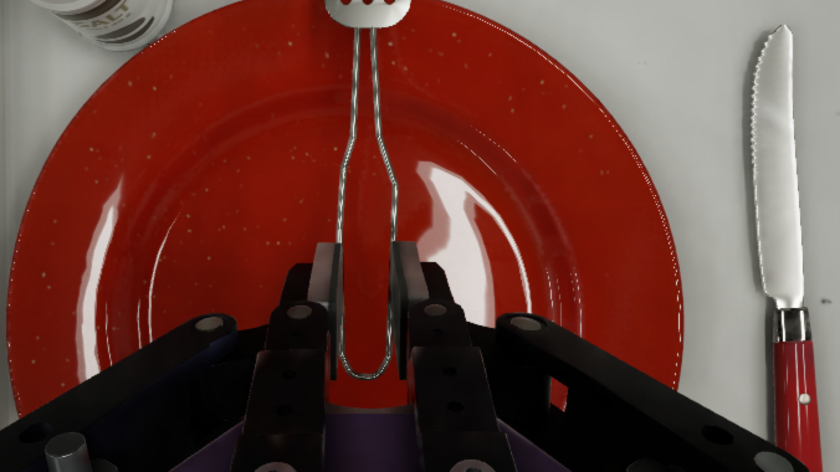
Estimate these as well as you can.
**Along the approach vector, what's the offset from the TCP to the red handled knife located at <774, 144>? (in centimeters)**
8.0 centimetres

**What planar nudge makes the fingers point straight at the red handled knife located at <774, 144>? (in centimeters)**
Right by 16.0 centimetres; up by 1.6 centimetres

